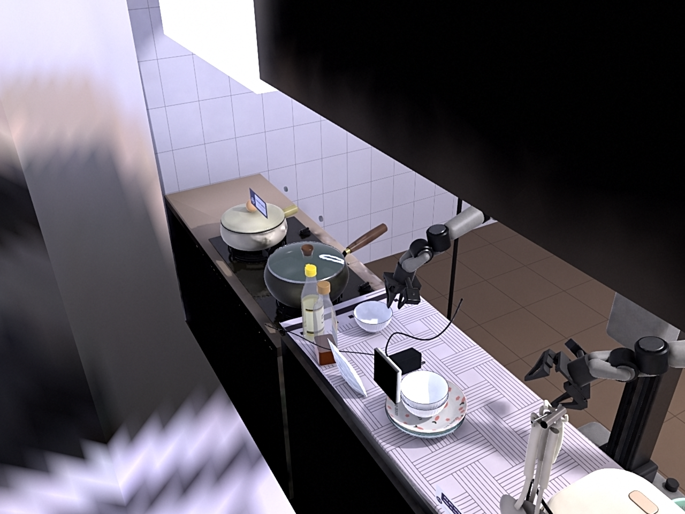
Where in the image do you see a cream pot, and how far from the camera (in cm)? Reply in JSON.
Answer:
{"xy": [272, 239], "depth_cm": 225.8}

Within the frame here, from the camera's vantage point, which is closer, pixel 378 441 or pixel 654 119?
pixel 654 119

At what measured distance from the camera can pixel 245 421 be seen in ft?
8.502

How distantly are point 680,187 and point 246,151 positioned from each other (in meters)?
2.537

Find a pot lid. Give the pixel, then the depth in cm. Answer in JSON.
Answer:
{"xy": [327, 262], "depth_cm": 195.1}

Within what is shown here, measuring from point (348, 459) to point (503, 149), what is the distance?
1.116m

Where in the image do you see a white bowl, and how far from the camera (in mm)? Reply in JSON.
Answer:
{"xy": [372, 312], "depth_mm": 1876}

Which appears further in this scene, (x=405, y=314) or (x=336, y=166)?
(x=336, y=166)

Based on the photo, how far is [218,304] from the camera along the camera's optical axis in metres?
2.458

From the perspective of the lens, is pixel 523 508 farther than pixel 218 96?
No

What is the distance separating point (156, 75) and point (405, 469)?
194.7 cm

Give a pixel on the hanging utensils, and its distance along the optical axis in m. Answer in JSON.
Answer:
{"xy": [547, 449], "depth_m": 0.956}

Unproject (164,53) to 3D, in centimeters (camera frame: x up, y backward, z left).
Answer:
(84.3, -256.2, 74.0)

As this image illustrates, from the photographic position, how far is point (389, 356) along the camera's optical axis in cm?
131.7

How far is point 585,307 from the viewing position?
3.265 meters

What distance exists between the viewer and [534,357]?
2.932 metres

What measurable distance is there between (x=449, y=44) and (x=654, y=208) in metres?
0.348

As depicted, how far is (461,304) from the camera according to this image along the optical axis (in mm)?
3300

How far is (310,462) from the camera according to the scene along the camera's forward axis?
6.438 ft

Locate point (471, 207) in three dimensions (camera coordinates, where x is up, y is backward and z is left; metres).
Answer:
(0.142, -1.768, -0.370)

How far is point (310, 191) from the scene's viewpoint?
324.1 centimetres
